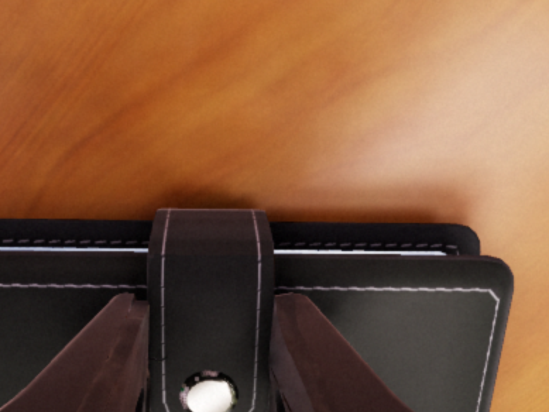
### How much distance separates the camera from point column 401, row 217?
4.5 inches

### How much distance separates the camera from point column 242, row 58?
3.9 inches

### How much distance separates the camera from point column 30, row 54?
3.7 inches

